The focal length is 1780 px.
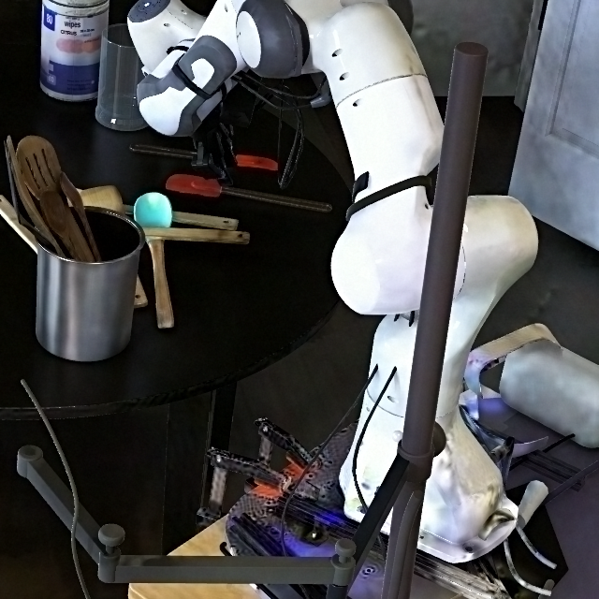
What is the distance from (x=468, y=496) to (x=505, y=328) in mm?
1889

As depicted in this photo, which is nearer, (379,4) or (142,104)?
(379,4)

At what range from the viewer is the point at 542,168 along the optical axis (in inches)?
167.21

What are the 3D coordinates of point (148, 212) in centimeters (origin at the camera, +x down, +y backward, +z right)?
(-12.9, -265.8, -22.6)

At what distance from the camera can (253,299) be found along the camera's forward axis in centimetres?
253.2

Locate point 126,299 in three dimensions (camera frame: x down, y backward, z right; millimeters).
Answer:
(-1, -2336, -227)

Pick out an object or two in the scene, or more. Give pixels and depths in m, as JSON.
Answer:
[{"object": "small red silicone scraper", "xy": [140, 149], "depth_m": 2.844}, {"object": "teal spoon", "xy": [168, 314], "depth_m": 2.453}, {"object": "wooden spatula", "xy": [168, 233], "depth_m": 2.607}, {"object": "large red scraper", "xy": [180, 182], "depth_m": 2.766}]

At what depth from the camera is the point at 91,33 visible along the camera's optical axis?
2.905 metres

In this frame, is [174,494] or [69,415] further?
[174,494]

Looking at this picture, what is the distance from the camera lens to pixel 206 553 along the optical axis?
2105 millimetres

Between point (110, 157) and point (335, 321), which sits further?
point (335, 321)

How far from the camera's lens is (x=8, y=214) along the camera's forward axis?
103.43 inches

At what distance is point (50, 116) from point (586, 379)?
1.067m

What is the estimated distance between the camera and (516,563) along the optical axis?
84.01 inches

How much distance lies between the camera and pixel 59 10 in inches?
113.32

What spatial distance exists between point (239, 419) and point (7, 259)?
3.567ft

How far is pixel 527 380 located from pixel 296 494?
0.365 meters

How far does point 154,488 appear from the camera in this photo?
10.948 feet
